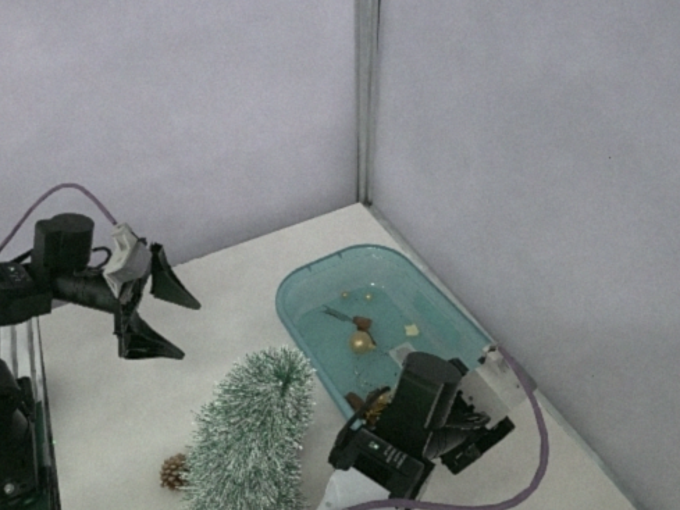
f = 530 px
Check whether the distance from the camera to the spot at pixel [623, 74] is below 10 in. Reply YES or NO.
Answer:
NO
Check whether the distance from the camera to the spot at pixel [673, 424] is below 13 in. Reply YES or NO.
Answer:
NO
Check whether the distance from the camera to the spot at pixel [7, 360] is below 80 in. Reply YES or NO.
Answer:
YES
